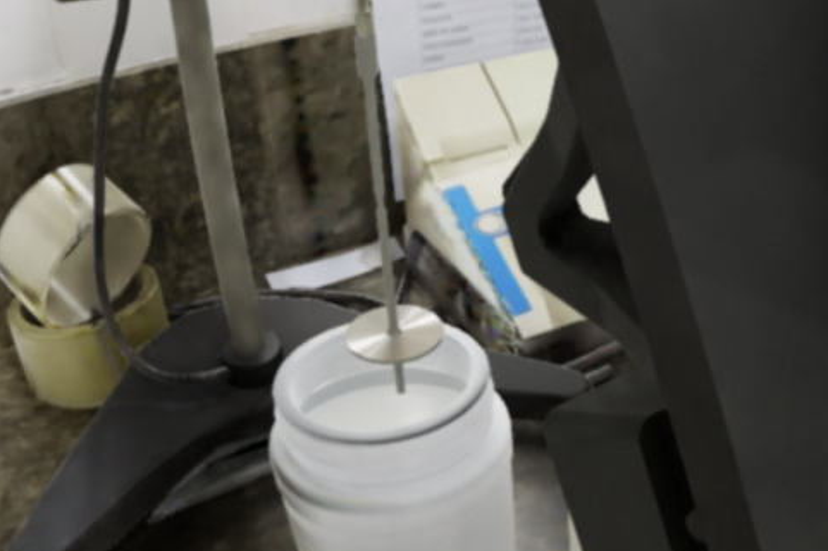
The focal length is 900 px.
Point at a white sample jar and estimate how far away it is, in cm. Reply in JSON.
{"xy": [360, 524], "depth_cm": 28.8}
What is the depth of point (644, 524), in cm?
7.2
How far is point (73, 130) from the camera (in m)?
0.496
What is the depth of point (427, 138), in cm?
52.7
